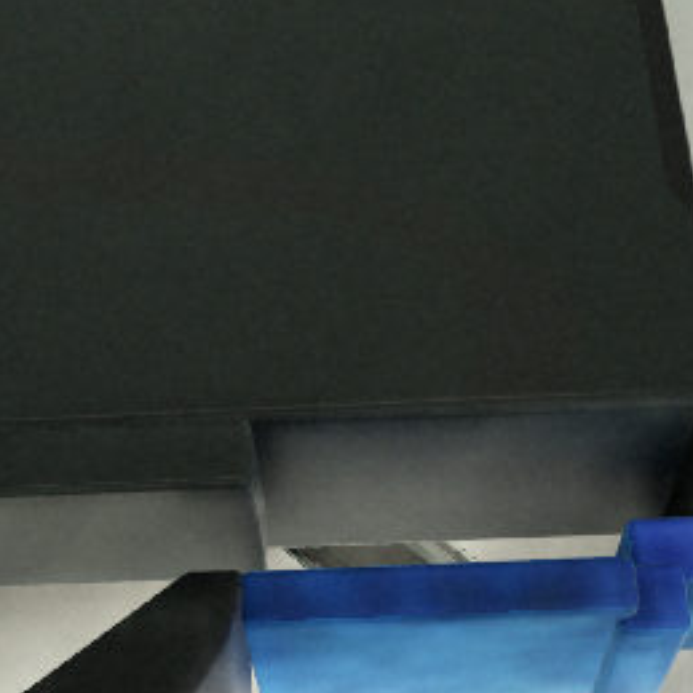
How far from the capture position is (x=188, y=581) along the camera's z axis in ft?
0.340

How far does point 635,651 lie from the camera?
107 millimetres

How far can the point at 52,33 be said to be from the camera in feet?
0.402

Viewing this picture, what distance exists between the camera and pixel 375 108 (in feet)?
0.387

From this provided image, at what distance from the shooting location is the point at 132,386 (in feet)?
0.350

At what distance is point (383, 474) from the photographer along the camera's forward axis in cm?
11.4

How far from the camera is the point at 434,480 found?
0.115 m
